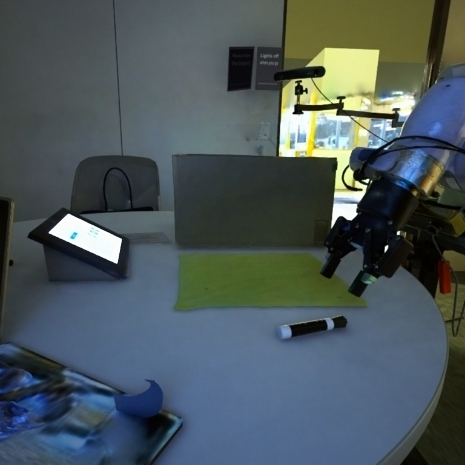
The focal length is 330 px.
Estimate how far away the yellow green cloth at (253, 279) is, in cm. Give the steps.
True span ≈ 35.3 cm
Opposite edges: (179, 281), (339, 278)
Span in pixels = √((339 − 179)² + (281 − 278)²) = 160 px
Distance from the camera = focal length × true span ÷ span in pixels = 330 × 35.3 ÷ 160 = 72.8 cm
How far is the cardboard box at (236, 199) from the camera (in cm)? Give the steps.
True span ≈ 45.4 cm
Opposite edges: (174, 199), (333, 201)
Span in pixels = √((333 − 174)² + (201 − 199)²) = 159 px
Distance from the camera = focal length × true span ÷ span in pixels = 330 × 45.4 ÷ 159 = 94.2 cm
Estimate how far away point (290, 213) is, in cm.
94.3
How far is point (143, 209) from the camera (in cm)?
151.3
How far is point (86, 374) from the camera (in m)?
0.408
